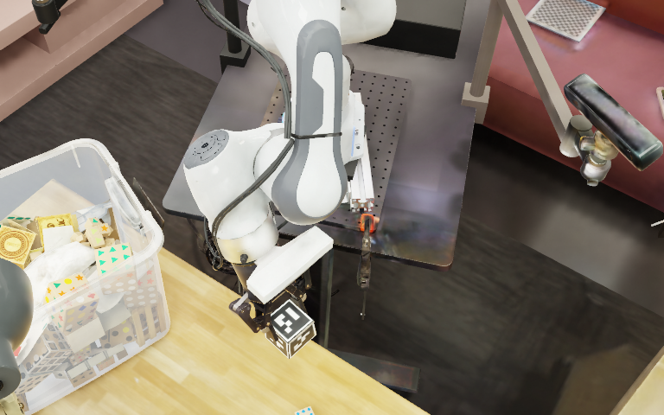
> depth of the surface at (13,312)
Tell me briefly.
Roughly 0.91 m.
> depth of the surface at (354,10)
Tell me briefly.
Roughly 1.19 m.
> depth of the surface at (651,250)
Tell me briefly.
Roughly 2.41 m.
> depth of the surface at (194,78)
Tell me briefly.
Roughly 2.85 m.
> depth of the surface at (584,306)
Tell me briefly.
Roughly 2.27 m.
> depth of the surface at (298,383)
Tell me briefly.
Roughly 1.30 m.
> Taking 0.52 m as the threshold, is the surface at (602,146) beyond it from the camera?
Yep.
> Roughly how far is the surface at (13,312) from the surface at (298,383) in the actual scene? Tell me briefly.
Approximately 0.54 m.
